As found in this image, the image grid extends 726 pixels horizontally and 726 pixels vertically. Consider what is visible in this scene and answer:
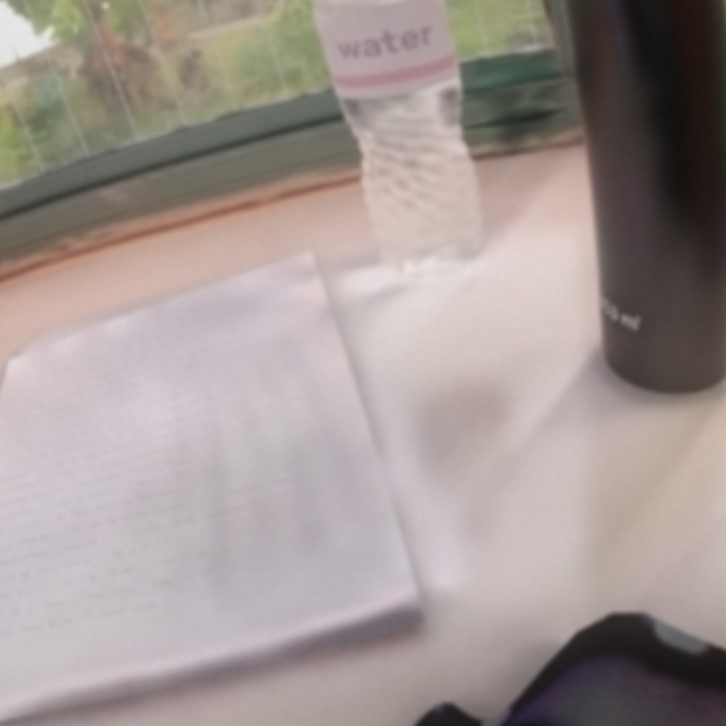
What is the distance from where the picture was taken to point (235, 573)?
0.880ft

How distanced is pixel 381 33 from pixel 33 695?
0.33 metres

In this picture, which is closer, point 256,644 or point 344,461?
point 256,644

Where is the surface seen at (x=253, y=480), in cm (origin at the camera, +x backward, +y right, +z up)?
(-31.4, -4.5, -4.8)

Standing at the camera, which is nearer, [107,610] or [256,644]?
[256,644]

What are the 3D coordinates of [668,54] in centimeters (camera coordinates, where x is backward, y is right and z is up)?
(-24.5, 10.9, 10.7)

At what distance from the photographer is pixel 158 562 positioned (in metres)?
0.28

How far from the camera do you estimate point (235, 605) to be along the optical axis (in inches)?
10.01

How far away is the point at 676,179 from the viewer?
26.8 cm

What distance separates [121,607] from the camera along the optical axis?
26.1 centimetres

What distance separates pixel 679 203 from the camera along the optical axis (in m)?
0.27

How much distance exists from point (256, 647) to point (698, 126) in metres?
0.24

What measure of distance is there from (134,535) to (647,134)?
0.25 metres

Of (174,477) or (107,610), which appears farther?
(174,477)

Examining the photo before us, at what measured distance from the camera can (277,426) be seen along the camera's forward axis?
343mm

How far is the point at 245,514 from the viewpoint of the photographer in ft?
0.97

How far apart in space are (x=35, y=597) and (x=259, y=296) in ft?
0.73

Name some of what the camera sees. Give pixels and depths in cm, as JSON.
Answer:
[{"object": "white paper sheet", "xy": [261, 506], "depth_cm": 29.8}, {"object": "clear water bottle", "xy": [416, 110], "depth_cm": 38.5}, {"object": "black thermos", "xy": [647, 187], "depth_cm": 27.4}]
